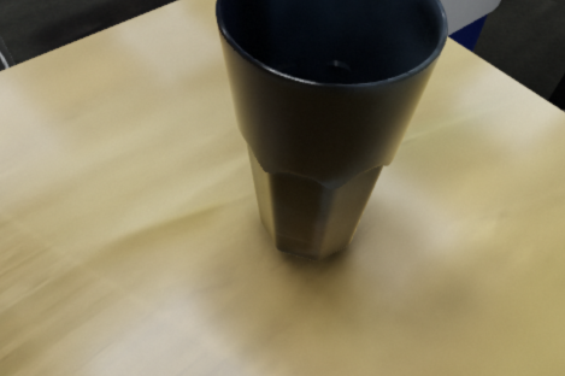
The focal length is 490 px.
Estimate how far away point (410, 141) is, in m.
0.303
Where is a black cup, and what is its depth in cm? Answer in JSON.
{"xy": [346, 89], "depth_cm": 13.8}
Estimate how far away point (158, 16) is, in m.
0.356
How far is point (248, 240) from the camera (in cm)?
25.2
